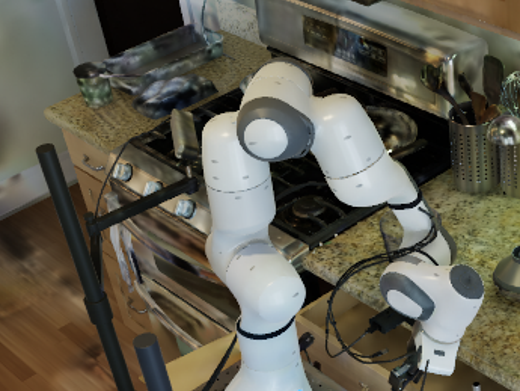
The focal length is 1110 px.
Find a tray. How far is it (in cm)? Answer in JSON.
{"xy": [171, 47], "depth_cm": 339.2}
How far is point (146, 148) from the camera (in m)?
2.922
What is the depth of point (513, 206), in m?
2.596
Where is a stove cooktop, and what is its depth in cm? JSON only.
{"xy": [350, 221], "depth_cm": 258.6}
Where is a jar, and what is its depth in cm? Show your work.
Location: (88, 79)
Edges: (87, 62), (102, 107)
Apparent span = sqrt((102 - 87)^2 + (107 - 62)^2) = 47 px
Physical span ≈ 12.9 cm
Depth = focal length * physical span / apparent span = 1110 * 12.9 / 47 = 304.7 cm
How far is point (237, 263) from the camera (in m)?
1.943
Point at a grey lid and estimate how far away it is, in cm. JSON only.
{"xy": [514, 283], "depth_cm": 229.5}
